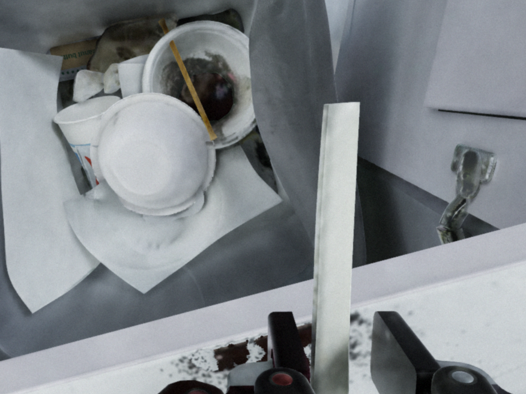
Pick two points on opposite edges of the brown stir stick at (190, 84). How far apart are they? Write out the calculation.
Real size ~ 13.2 cm
Edge pixels: (171, 40), (214, 139)
Apparent size = sqrt((214 - 171)**2 + (139 - 40)**2) = 108 px
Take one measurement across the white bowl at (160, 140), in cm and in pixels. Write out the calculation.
Real size ~ 14.9 cm
Edge pixels: (107, 109), (196, 194)
Apparent size = sqrt((196 - 107)**2 + (194 - 109)**2) = 123 px
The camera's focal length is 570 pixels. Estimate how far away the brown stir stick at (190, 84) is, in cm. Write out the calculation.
Distance = focal length * real size / apparent size = 570 * 13.2 / 108 = 69.7 cm
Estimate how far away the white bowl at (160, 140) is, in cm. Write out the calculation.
Distance = focal length * real size / apparent size = 570 * 14.9 / 123 = 69.0 cm
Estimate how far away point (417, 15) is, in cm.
53.7
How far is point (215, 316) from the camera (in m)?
0.240
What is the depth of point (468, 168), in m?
0.370
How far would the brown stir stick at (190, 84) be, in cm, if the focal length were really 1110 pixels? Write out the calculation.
Distance = focal length * real size / apparent size = 1110 * 13.2 / 108 = 135.7 cm
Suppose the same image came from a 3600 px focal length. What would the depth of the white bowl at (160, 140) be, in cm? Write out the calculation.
Distance = focal length * real size / apparent size = 3600 * 14.9 / 123 = 436.1 cm
